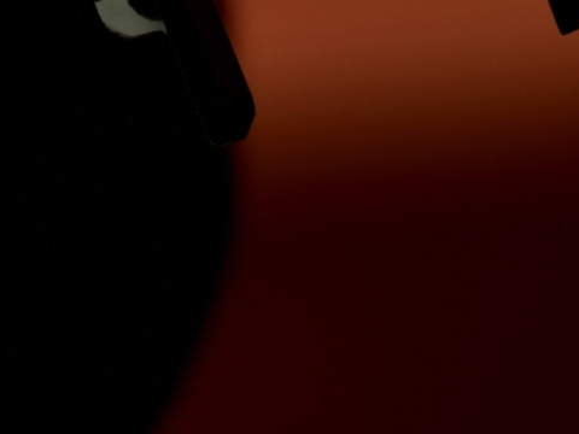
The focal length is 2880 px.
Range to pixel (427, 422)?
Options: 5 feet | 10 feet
5 feet

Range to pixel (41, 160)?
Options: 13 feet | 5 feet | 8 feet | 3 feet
5 feet

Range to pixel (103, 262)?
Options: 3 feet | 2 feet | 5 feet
5 feet

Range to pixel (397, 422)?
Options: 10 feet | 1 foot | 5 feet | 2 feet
5 feet

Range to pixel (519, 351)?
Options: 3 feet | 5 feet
5 feet

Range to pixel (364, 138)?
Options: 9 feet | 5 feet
5 feet

